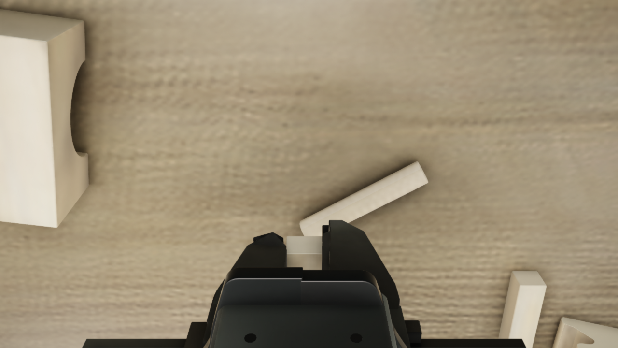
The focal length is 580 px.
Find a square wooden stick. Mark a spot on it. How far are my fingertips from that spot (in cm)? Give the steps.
Where the fingertips would meet: pixel (304, 267), depth ≈ 16.9 cm
Square wooden stick: pixel (520, 327), depth ≈ 22.8 cm
Ahead = object depth - fingertip depth = 22.8 - 16.9 = 5.9 cm
Right of the fingertips ≈ 8.5 cm
Down from the fingertips ≈ 3.3 cm
Total distance = √(ahead² + right² + down²) = √(5.9² + 8.5² + 3.3²) = 10.9 cm
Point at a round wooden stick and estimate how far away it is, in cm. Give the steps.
Pixel: (402, 185)
Opposite edges: (302, 232), (423, 171)
Span in pixels = √((423 - 302)² + (232 - 171)²) = 136 px
Physical span ≈ 4.9 cm
Depth = focal length · physical span / span in pixels = 580 · 4.9 / 136 = 20.9 cm
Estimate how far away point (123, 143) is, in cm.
20.4
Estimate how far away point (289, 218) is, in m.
0.218
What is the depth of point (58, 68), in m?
0.168
